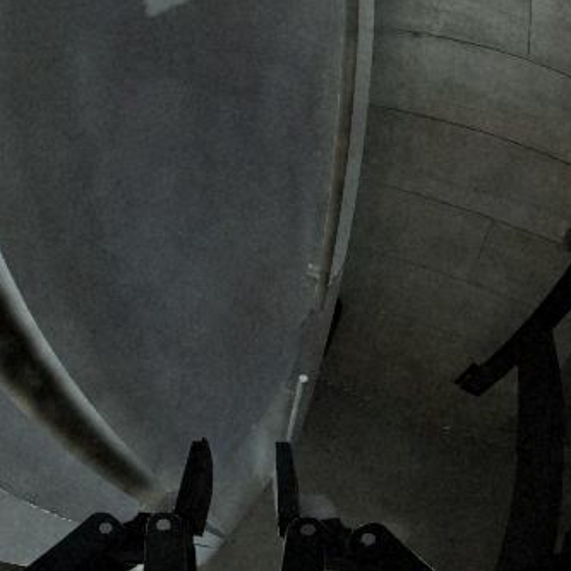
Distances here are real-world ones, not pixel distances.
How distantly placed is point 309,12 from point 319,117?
0.068 meters

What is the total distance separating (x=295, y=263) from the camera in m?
0.218

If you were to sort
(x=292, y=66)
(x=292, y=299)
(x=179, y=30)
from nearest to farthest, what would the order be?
(x=179, y=30) < (x=292, y=66) < (x=292, y=299)

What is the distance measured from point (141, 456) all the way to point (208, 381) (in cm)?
5.5

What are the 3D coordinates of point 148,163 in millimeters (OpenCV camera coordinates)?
(-38, -33, 74)

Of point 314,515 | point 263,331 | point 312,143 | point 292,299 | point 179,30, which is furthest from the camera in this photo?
point 292,299

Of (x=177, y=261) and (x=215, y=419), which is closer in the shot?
(x=177, y=261)

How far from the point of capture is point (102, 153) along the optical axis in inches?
2.34

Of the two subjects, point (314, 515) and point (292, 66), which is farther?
point (292, 66)

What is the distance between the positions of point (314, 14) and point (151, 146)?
0.130 metres

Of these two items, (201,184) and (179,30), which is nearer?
(179,30)

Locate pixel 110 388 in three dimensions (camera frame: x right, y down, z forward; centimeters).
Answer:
(-5.9, 3.8, 9.0)

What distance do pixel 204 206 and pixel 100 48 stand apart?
6.6 cm

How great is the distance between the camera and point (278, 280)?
19.9 cm

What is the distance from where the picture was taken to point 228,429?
217 mm

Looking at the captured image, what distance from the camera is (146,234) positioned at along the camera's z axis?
0.276 ft

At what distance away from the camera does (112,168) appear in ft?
0.211

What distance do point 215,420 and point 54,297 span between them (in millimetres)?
152

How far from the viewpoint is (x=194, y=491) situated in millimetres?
86

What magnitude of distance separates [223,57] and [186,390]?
14.3 cm

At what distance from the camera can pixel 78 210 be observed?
0.196 ft

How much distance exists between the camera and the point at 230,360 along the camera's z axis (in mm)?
174

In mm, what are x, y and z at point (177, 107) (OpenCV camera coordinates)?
(-31, -52, 74)
